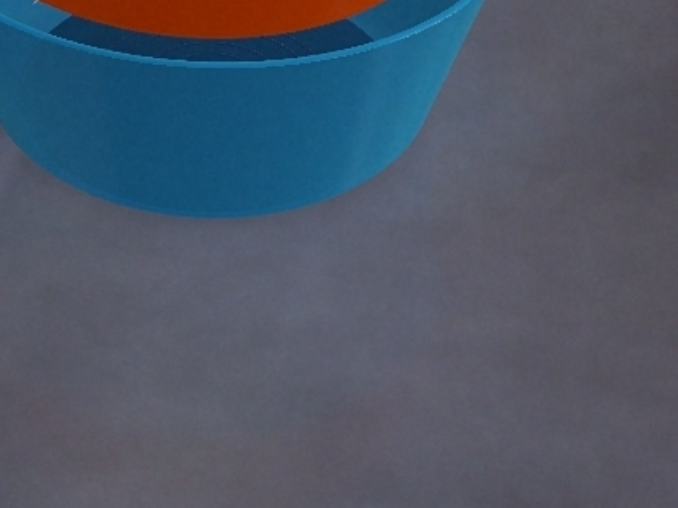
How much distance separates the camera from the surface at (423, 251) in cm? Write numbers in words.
Twenty-five centimetres.

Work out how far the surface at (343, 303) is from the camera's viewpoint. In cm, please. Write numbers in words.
Twenty-four centimetres.

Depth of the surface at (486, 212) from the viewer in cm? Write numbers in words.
Twenty-six centimetres.

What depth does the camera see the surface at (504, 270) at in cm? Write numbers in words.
Twenty-five centimetres.

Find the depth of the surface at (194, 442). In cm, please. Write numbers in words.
Twenty-one centimetres.

